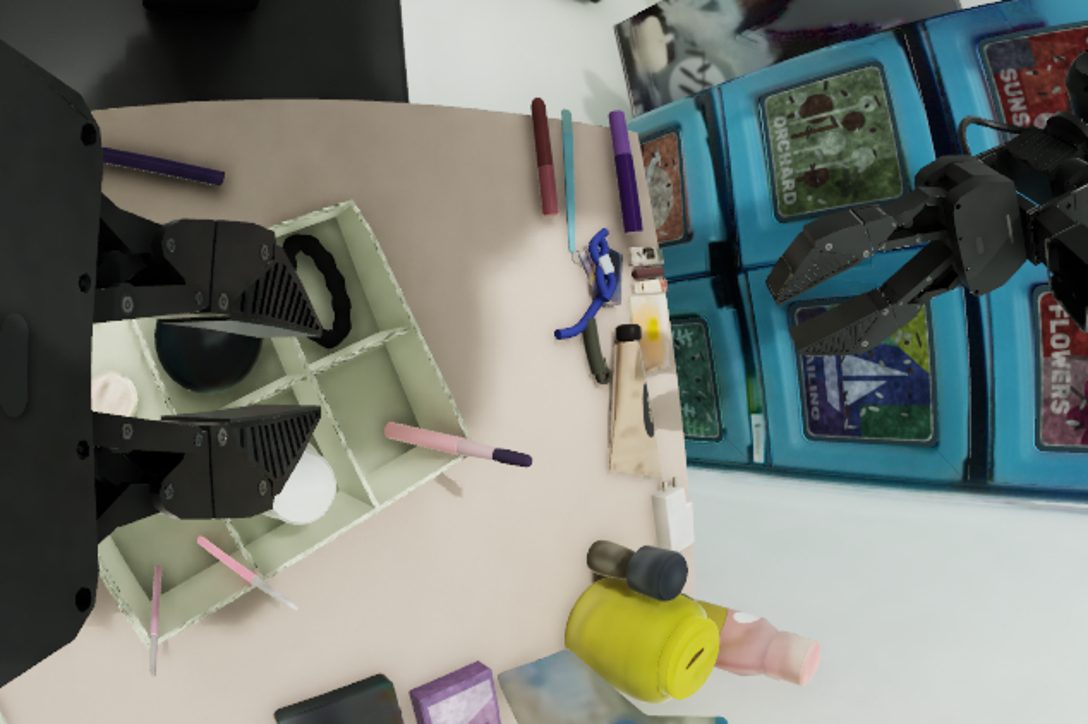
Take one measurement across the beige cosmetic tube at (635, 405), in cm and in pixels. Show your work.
Real size ≈ 13.8 cm
Endpoints: (635, 324), (635, 473)
Apparent size = 473 − 324 = 149 px
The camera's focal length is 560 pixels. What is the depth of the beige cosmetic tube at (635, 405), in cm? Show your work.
Distance = focal length × real size ÷ apparent size = 560 × 13.8 ÷ 149 = 51.9 cm
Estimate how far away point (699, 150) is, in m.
0.948
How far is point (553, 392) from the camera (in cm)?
45.8
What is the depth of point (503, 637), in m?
0.426
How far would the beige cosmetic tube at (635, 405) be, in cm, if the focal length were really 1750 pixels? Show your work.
Distance = focal length × real size ÷ apparent size = 1750 × 13.8 ÷ 149 = 162.1 cm
